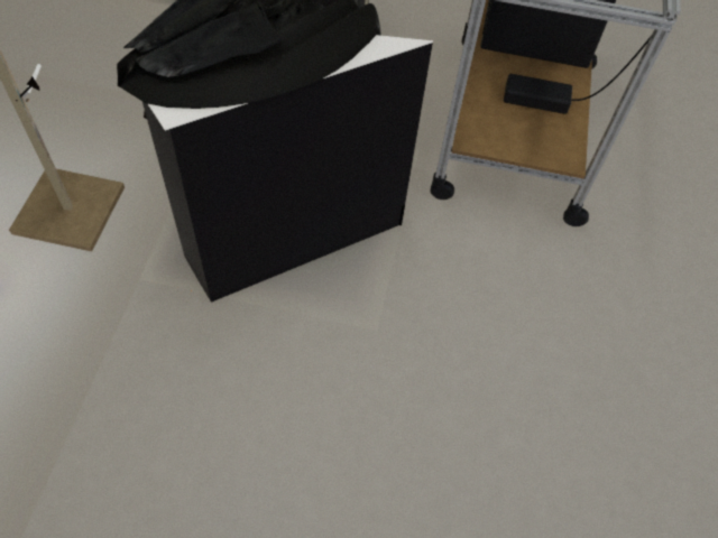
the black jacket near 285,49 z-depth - 1.1 m.
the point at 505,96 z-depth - 1.6 m.
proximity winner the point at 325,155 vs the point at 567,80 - The point at 325,155.
